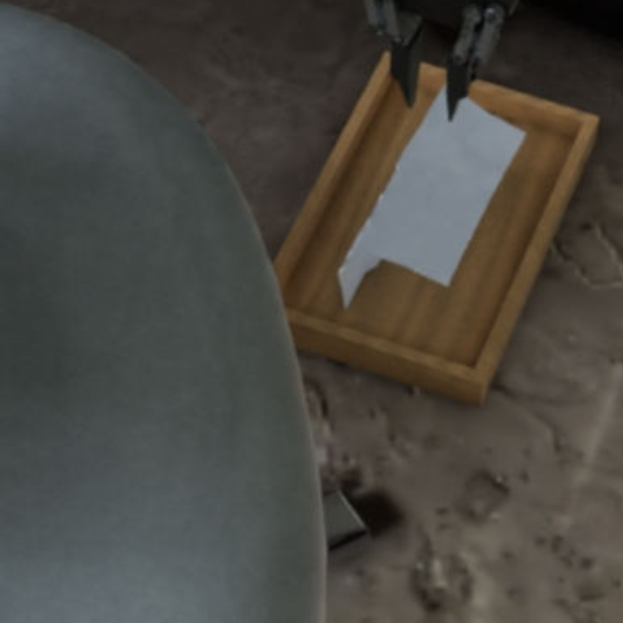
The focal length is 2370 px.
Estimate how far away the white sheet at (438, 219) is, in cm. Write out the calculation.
Actual span ≈ 6.0 cm
Opposite edges: (385, 190), (470, 236)
Span in the image = sqrt((470 - 385)^2 + (236 - 190)^2) = 97 px
Depth = focal length * actual span / span in the image = 2370 * 6.0 / 97 = 146.6 cm
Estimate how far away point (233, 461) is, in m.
1.092
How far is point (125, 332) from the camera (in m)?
1.121
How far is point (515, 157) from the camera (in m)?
1.547
